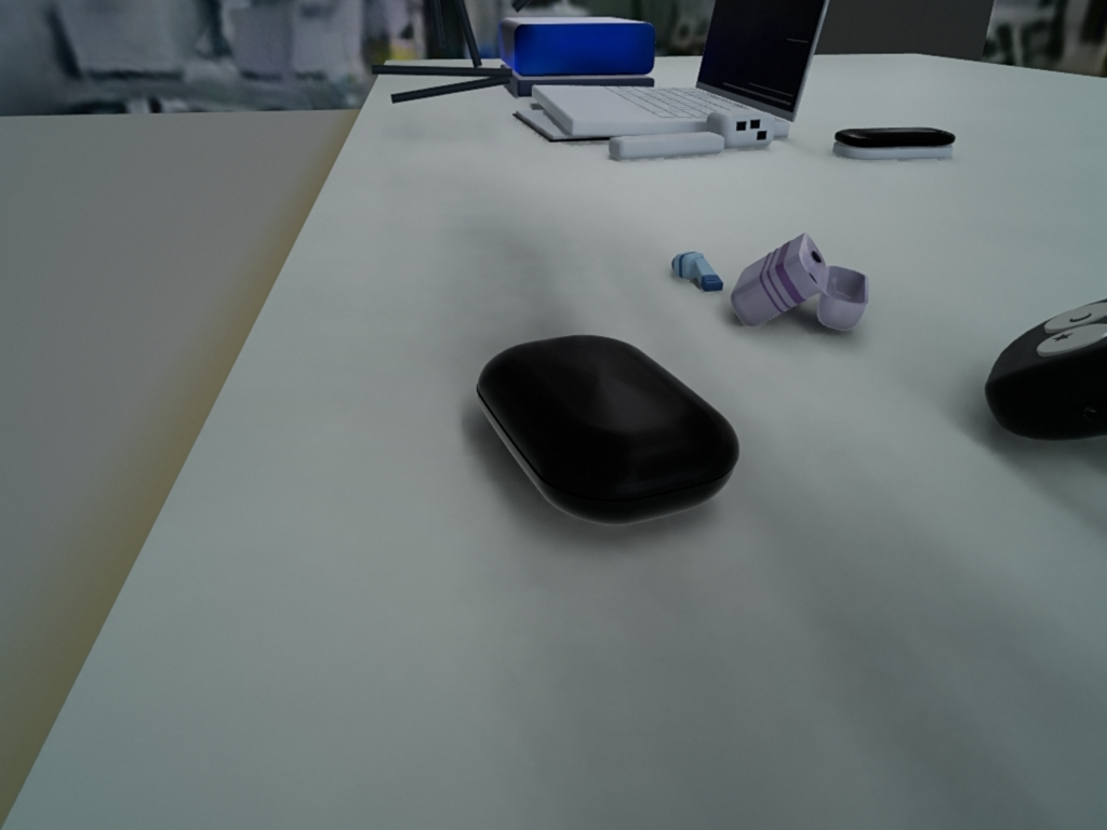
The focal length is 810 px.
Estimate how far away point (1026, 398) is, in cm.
24.4
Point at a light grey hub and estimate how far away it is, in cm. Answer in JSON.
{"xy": [723, 134], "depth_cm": 72.5}
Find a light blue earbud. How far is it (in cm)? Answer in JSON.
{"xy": [690, 262], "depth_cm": 40.2}
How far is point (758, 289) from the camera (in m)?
0.34
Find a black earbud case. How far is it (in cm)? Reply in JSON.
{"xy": [589, 388], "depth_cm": 23.1}
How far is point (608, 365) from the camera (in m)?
0.24
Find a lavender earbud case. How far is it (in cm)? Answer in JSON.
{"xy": [843, 295], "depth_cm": 36.9}
